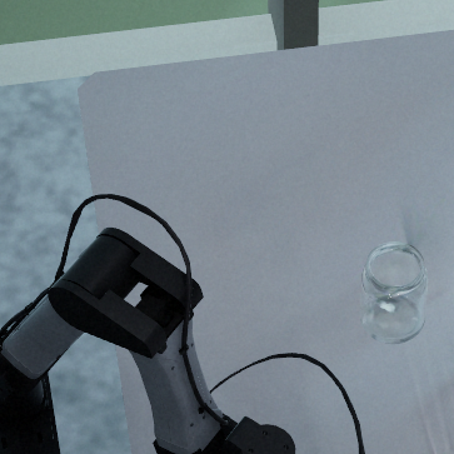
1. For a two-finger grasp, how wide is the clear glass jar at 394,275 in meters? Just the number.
0.08
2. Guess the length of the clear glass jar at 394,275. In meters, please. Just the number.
0.13
